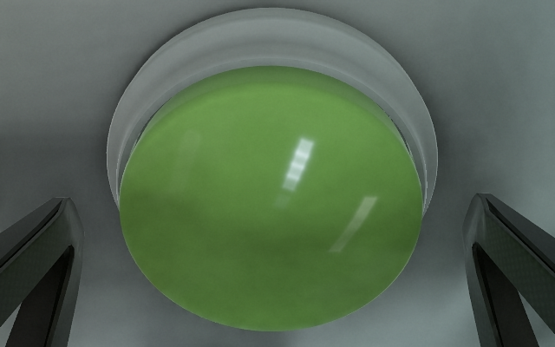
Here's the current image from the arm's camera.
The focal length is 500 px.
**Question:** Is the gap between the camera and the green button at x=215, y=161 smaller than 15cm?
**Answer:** Yes.

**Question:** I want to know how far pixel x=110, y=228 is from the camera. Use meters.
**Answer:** Pixel x=110, y=228 sits 0.150m from the camera.

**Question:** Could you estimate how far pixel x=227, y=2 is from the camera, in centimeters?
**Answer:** The range from the camera to pixel x=227, y=2 is 11.5cm.

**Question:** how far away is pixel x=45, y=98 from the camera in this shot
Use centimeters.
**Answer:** Pixel x=45, y=98 has a depth from the camera of 12.8cm.

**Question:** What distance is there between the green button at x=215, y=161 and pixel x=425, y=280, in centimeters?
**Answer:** Between the green button at x=215, y=161 and pixel x=425, y=280, the distance is 9.3cm.

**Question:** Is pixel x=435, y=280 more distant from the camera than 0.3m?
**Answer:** No.

